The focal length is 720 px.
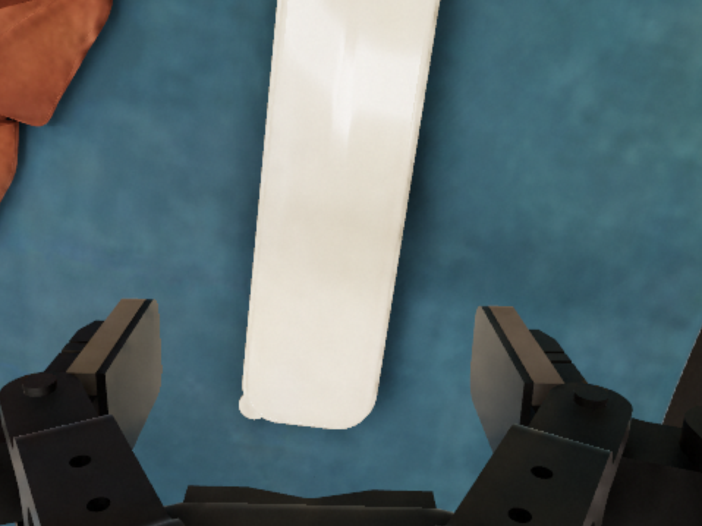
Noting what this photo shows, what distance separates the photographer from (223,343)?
286mm

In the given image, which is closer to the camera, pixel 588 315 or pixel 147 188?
pixel 147 188

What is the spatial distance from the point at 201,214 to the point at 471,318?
0.112 meters

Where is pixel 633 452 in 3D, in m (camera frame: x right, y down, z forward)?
(0.041, 0.028, 0.108)

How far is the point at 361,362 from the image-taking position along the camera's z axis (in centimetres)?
26.6

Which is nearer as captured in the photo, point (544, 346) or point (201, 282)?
point (544, 346)

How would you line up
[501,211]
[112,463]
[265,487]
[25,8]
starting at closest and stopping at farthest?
1. [112,463]
2. [25,8]
3. [501,211]
4. [265,487]

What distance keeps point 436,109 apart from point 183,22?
0.093 m

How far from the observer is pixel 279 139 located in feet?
0.781

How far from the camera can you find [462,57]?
0.252 m

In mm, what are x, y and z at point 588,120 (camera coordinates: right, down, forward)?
(84, -50, 260)

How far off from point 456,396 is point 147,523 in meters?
0.233

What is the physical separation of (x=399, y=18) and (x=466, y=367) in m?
0.138

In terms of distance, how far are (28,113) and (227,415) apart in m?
0.140

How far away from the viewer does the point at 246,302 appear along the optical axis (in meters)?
0.281

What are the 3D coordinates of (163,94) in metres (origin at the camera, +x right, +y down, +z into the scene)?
(-0.067, -0.060, 0.254)

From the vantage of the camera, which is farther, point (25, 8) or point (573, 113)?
point (573, 113)

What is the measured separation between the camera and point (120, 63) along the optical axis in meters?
0.250

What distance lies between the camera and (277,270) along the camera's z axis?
0.253 m

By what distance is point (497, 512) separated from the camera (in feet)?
0.255

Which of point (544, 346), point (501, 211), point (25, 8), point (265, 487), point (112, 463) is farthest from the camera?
point (265, 487)

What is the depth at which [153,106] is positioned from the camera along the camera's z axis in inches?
10.05

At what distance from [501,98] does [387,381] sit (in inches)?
4.65
